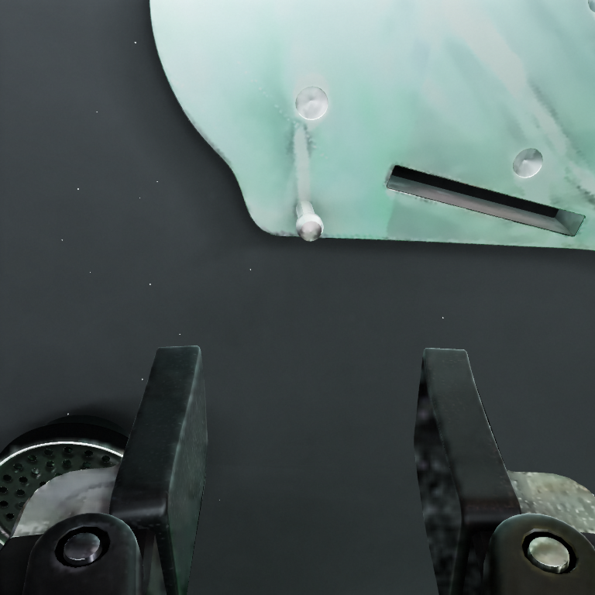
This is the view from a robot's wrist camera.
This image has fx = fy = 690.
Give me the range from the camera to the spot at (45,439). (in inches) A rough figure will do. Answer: approx. 13 inches
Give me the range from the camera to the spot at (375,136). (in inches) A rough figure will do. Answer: approx. 11 inches
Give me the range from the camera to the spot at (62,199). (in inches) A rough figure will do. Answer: approx. 12 inches
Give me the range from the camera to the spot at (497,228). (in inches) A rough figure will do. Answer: approx. 12 inches
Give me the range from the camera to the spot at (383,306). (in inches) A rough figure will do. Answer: approx. 14 inches
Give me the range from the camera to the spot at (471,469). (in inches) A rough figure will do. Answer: approx. 3 inches
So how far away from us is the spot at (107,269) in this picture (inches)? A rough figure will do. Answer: approx. 13 inches
